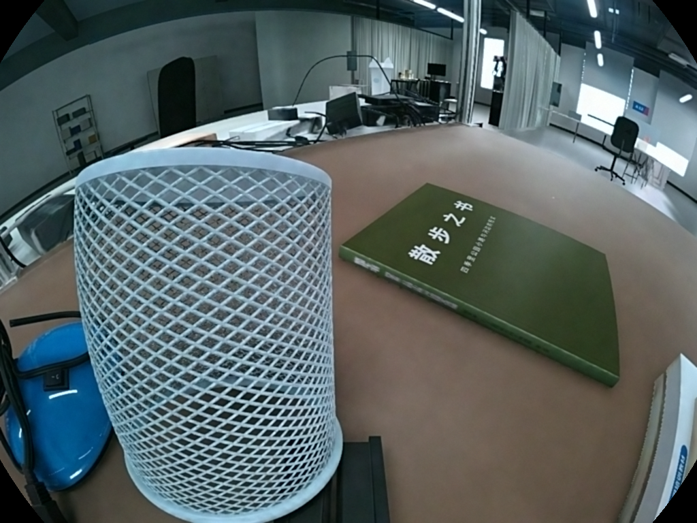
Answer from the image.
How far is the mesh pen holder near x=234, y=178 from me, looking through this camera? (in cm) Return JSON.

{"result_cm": 6.6}

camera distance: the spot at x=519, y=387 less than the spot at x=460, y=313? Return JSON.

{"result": true}

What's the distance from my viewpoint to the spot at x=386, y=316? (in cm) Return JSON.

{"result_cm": 18.0}

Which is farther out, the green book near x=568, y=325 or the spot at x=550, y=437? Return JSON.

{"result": "green book near x=568, y=325"}

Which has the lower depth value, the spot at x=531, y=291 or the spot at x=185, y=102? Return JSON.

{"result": "spot at x=531, y=291"}

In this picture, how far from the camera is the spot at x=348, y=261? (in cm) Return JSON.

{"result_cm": 22.5}

